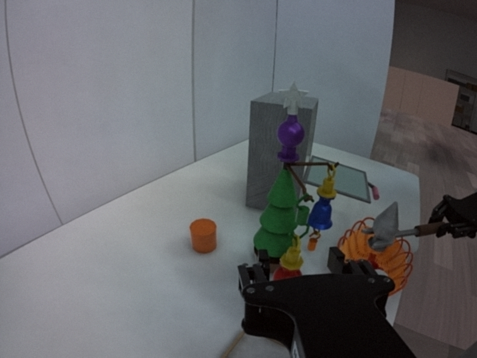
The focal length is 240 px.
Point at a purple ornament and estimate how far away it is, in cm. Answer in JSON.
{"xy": [294, 134], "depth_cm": 25.3}
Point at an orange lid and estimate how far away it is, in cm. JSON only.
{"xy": [206, 232], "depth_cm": 36.6}
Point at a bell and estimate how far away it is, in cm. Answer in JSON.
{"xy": [315, 221], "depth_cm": 32.7}
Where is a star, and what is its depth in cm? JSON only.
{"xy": [293, 102], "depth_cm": 24.7}
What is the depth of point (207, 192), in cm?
54.3
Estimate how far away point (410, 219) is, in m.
0.457
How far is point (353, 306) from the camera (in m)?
0.097
